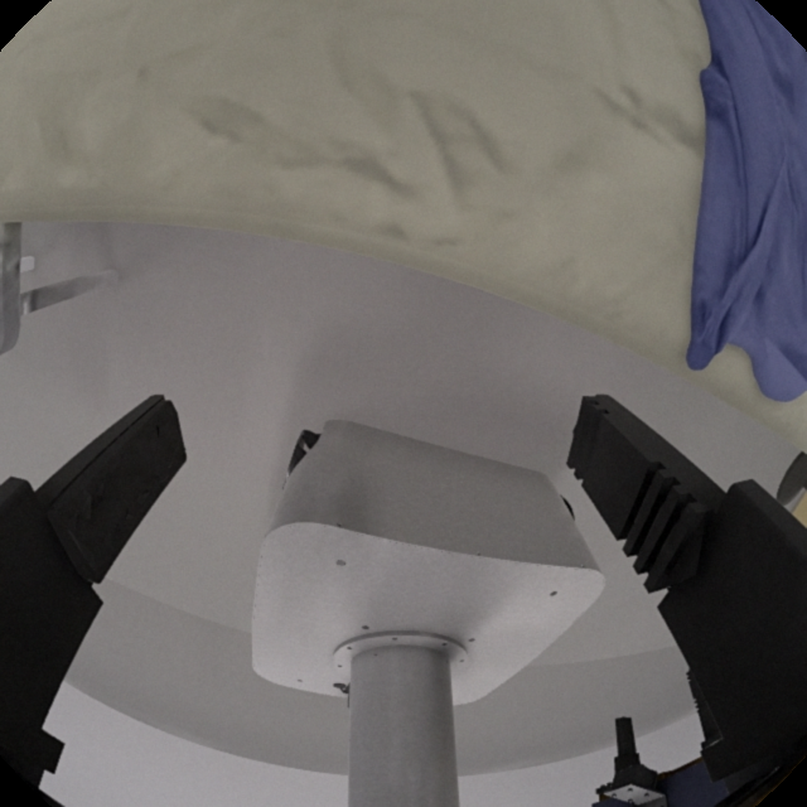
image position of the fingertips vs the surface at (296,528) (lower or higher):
higher
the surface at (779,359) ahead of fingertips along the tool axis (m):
0.084
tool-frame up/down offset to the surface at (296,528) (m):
0.276 down
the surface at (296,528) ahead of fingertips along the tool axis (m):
0.254
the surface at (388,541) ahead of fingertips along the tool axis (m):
0.253
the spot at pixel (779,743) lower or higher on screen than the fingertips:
lower
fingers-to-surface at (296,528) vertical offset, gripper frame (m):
0.276 down
